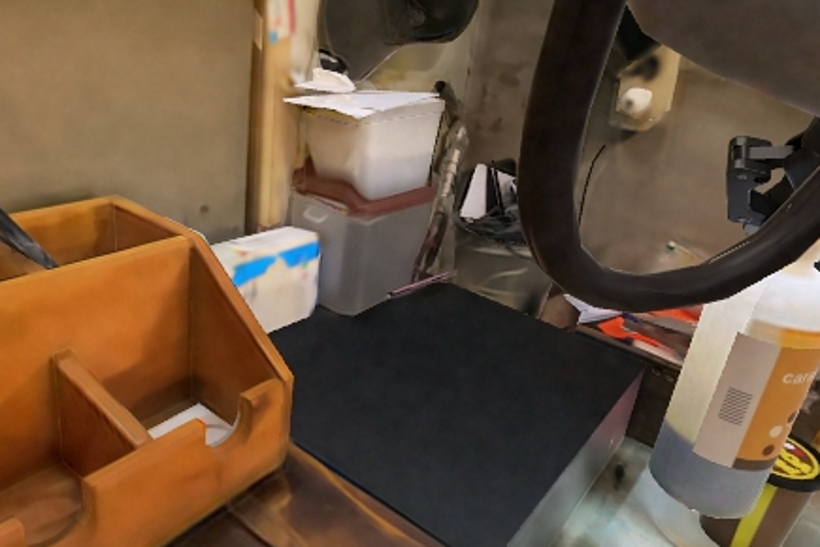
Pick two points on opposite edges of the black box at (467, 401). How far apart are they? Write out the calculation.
Physical size ≈ 32.5 cm
Edges: (344, 316), (591, 486)
Apparent size = √((591 − 344)² + (486 − 316)²) = 300 px
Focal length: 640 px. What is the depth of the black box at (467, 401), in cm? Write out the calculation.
Distance = focal length × physical size ÷ apparent size = 640 × 32.5 ÷ 300 = 69.3 cm
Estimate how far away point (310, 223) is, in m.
0.766
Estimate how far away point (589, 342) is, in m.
0.784
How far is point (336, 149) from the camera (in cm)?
68.8
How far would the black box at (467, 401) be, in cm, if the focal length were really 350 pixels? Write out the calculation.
Distance = focal length × physical size ÷ apparent size = 350 × 32.5 ÷ 300 = 37.9 cm
